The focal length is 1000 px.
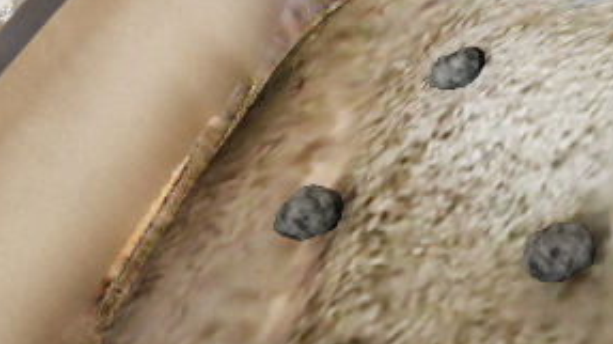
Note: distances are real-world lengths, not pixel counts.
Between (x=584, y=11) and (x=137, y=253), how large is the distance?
192 mm

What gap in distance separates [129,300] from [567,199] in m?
0.170

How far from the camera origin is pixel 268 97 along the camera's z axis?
0.450 metres

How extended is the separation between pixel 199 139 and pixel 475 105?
13.3 cm

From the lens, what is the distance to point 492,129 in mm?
339

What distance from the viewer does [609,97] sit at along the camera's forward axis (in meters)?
0.307

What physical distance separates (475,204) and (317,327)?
0.214 feet

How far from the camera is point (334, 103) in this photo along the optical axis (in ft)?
1.380

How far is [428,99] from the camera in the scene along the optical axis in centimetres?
37.7

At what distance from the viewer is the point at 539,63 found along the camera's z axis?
0.343 metres

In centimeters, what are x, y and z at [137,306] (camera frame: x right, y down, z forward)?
(-6.2, 4.9, 37.1)

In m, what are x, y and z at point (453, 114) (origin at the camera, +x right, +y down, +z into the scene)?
(0.053, -0.021, 0.358)

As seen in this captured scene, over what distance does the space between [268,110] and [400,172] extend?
0.340 feet

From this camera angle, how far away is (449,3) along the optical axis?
0.425 meters

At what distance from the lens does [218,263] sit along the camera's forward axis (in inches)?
14.59

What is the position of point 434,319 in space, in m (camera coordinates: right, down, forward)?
(0.038, 0.044, 0.296)

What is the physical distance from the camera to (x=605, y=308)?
264 millimetres
